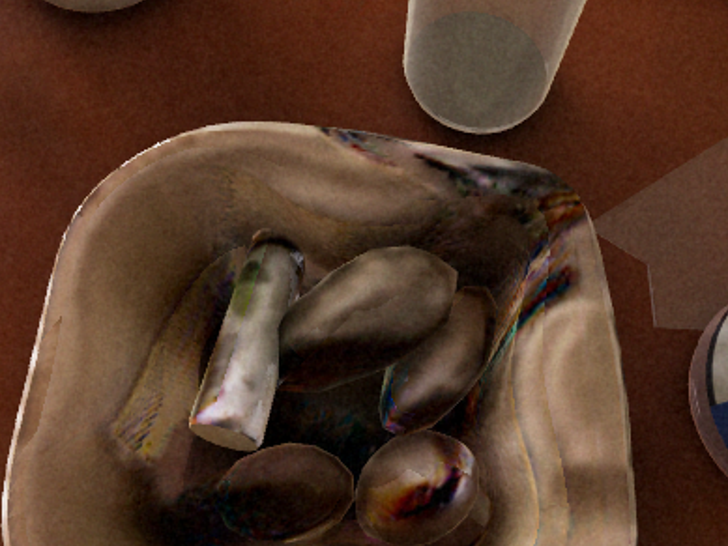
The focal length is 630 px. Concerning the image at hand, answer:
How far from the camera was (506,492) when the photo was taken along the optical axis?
0.126 metres

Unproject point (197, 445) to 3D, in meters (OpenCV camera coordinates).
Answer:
(-0.039, 0.041, 0.145)

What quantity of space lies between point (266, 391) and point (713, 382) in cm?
10.6

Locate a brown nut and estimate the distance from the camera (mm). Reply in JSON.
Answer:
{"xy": [422, 479], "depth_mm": 123}

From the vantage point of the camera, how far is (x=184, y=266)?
14.9cm

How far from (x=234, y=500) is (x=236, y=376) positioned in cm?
2.8

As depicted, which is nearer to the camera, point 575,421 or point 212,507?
point 575,421

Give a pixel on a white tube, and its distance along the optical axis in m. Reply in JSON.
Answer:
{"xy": [246, 331], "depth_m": 0.127}

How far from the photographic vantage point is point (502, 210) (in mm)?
138

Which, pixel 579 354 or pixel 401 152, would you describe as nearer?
pixel 579 354

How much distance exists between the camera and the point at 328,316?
12.7 centimetres

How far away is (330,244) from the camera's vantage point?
0.142 meters

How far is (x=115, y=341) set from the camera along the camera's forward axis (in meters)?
0.128

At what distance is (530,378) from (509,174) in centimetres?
4.4

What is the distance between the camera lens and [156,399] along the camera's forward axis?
138 millimetres

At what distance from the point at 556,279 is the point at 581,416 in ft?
0.098

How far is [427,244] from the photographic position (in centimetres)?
14.6

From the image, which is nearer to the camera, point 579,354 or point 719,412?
point 579,354

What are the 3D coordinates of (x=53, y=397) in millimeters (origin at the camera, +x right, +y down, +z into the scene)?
(-55, 23, 113)
